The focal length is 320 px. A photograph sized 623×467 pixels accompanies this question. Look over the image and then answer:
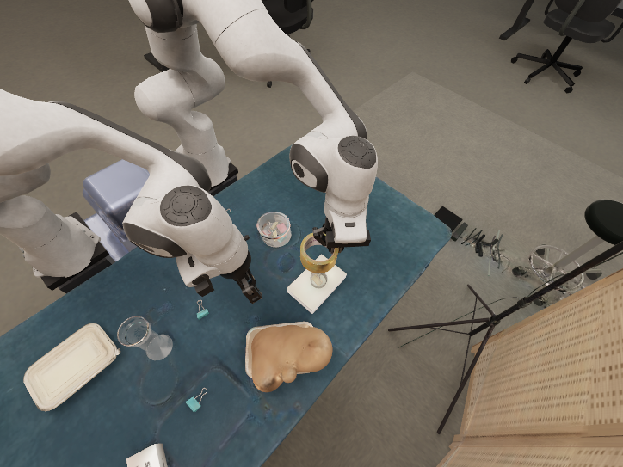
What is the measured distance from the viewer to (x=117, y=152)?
514 mm

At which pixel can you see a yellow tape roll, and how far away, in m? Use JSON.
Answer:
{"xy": [307, 265], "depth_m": 0.817}

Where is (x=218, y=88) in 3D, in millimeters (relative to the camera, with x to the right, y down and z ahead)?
(-266, -419, 906)

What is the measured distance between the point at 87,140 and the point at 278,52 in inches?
13.20

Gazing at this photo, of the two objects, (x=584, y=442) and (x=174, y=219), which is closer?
(x=174, y=219)

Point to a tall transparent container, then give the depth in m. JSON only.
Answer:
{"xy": [158, 343], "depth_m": 0.783}

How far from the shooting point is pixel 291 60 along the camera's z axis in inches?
22.26

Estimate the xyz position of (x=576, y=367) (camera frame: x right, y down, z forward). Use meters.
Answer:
(0.737, 0.373, 0.889)

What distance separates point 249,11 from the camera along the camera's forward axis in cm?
50.7

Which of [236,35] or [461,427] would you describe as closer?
[236,35]

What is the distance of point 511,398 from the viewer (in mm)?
1120

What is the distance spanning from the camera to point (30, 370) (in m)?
0.763

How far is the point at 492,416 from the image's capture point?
1187 millimetres

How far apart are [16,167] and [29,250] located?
54.1 centimetres

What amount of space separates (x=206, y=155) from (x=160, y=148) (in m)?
0.515

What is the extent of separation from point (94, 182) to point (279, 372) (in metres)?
0.910

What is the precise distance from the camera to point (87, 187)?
3.584 ft

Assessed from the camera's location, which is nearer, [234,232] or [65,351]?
[234,232]

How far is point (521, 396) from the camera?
1075 millimetres
